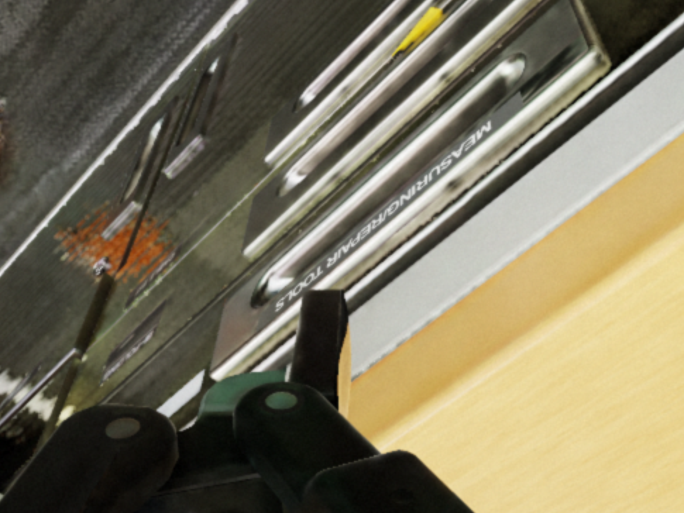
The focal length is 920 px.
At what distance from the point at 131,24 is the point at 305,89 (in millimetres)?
745

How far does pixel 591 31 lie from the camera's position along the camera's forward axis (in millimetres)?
302

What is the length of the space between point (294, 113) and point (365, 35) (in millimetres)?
60

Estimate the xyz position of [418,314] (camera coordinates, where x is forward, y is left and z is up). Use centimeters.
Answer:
(29.5, -2.5, -1.9)

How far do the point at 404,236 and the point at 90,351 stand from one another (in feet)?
1.07

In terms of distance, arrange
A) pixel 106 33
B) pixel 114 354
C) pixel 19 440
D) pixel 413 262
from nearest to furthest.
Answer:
1. pixel 413 262
2. pixel 114 354
3. pixel 19 440
4. pixel 106 33

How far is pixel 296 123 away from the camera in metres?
0.51

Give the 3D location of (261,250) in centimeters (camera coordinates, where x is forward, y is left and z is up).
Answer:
(44.6, 3.9, 0.3)

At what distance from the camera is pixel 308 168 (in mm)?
469

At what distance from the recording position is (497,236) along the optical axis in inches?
11.25

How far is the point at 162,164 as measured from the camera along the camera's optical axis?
81.1 cm

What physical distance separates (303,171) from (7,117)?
960mm

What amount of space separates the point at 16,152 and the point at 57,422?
870mm

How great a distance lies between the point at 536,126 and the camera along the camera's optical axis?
29.8 cm

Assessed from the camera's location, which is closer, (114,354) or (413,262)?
(413,262)

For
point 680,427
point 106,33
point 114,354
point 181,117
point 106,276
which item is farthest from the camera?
point 106,33

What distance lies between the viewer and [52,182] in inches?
53.75

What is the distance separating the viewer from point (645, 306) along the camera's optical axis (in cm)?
23.4

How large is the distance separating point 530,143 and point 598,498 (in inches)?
4.46

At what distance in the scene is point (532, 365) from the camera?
0.25m

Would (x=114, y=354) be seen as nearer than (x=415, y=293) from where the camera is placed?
No

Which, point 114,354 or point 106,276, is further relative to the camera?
point 106,276

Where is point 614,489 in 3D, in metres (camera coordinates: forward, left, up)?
(0.277, -0.083, -0.071)
